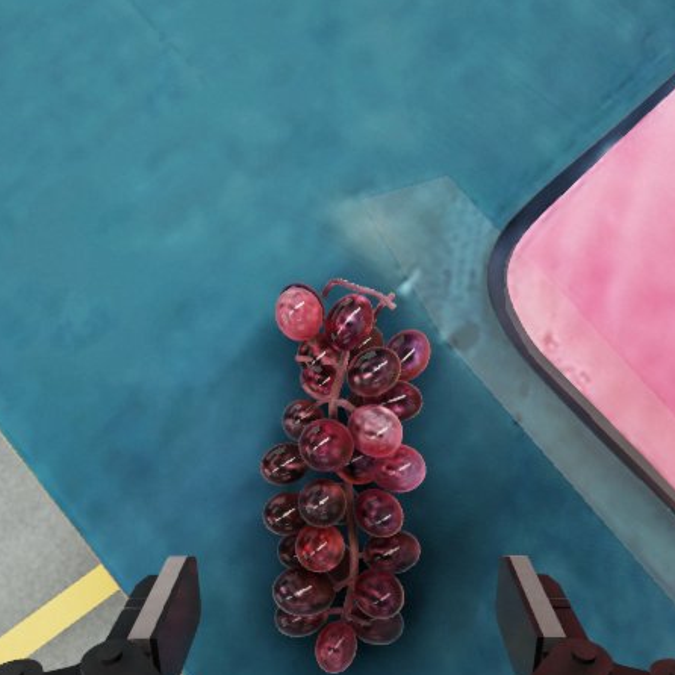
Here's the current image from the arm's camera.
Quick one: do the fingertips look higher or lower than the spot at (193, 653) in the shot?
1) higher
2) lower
1) higher
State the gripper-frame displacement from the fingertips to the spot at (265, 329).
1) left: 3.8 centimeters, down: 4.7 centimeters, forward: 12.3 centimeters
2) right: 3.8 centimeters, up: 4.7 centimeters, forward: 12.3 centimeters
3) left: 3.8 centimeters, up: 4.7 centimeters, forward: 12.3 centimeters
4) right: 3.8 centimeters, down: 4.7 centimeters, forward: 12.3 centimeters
3) left: 3.8 centimeters, up: 4.7 centimeters, forward: 12.3 centimeters
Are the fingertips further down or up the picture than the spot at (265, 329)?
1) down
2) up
1) down
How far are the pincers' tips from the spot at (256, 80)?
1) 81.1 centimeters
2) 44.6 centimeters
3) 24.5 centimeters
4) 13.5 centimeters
3) 24.5 centimeters
